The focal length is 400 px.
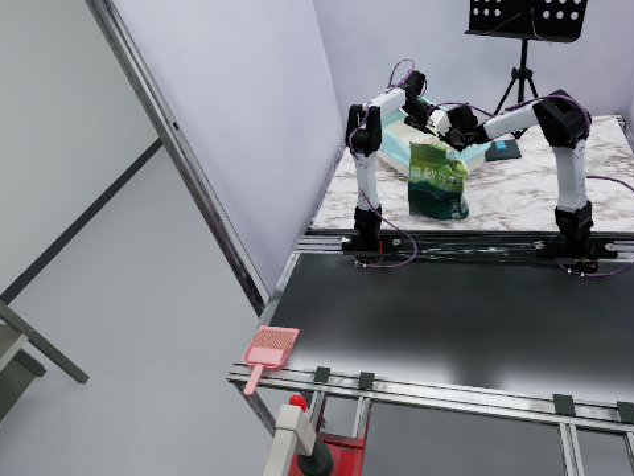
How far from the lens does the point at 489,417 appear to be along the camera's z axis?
92.8cm

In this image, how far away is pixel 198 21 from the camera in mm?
1012

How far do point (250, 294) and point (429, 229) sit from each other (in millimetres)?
649

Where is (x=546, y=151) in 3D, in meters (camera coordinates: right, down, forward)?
(0.886, -0.334, 1.567)

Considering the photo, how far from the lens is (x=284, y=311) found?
128.0 cm

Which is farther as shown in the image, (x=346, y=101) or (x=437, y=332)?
(x=346, y=101)

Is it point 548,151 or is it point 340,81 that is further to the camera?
point 340,81

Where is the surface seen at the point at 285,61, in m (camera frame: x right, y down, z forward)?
(-0.112, -0.635, 1.453)

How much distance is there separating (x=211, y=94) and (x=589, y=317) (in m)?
1.12

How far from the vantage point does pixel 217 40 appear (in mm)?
1081

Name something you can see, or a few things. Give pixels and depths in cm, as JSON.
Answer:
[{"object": "pink utensil", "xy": [267, 345], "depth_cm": 117.8}, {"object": "black tripod stand", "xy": [527, 24], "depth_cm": 133.0}, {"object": "dark grey base plate", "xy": [513, 147], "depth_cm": 161.2}]

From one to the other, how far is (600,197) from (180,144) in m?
1.30

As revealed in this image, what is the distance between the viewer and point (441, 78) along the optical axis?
174.6 centimetres

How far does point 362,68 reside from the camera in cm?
181.0

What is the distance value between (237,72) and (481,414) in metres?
1.10

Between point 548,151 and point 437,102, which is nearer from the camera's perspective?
point 548,151

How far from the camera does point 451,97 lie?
1.79 meters

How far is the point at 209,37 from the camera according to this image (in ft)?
3.44
